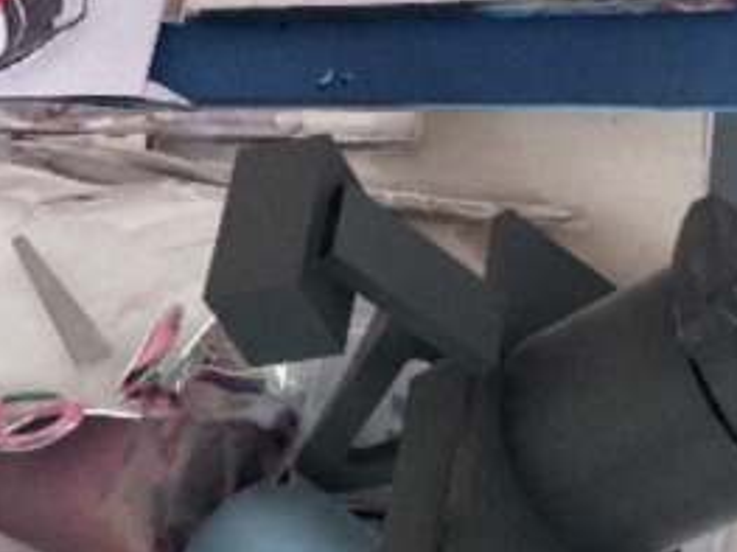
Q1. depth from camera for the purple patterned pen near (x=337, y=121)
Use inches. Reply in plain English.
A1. Roughly 28.8 inches.

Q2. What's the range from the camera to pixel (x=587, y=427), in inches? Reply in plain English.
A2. Maybe 20.7 inches.

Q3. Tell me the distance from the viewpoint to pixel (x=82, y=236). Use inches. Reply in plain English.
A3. I'd say 27.0 inches.

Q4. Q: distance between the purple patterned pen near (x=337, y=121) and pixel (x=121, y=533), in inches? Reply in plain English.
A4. approx 6.5 inches

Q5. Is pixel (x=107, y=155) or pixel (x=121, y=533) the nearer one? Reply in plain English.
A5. That would be pixel (x=121, y=533).

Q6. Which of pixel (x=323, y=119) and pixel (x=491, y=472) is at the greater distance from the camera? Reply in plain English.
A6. Pixel (x=323, y=119), by depth.

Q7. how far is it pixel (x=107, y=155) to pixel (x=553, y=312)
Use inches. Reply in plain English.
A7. They're about 8.2 inches apart.

